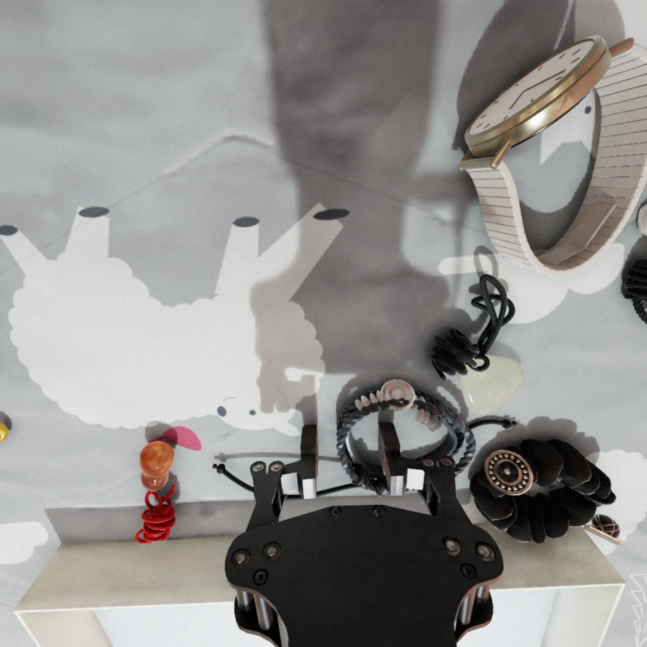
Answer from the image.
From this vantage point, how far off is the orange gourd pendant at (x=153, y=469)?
Maybe 16.7 centimetres.

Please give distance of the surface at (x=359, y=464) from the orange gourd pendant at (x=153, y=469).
About 10.9 centimetres apart.

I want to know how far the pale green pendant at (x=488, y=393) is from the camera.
Approximately 15.6 centimetres.

